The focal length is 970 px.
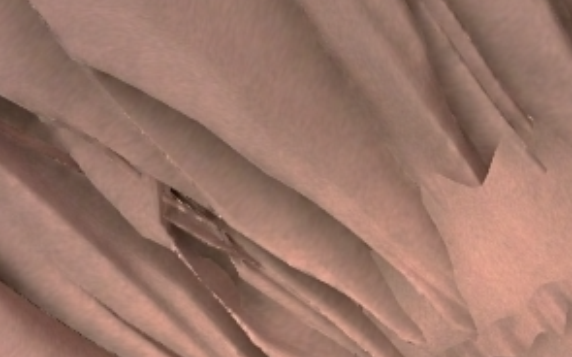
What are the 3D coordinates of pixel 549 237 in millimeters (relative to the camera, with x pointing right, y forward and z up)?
(66, 237, -15)

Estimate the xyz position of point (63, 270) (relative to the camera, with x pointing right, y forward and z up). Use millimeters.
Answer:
(-58, 265, -24)

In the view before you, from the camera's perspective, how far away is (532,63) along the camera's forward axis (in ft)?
0.728

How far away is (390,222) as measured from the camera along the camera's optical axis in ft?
0.791

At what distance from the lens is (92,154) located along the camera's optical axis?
25.6 cm

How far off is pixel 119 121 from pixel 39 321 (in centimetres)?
6.2

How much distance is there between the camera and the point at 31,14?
0.804ft

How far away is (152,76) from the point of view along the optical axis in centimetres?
23.8

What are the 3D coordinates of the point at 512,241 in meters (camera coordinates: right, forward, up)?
(0.057, 0.239, -0.016)

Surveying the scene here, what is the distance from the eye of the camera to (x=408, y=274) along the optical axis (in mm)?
246

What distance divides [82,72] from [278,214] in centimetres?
6.0

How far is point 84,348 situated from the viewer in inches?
11.02

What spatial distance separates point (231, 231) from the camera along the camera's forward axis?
259 mm

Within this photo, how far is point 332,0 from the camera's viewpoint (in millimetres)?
227
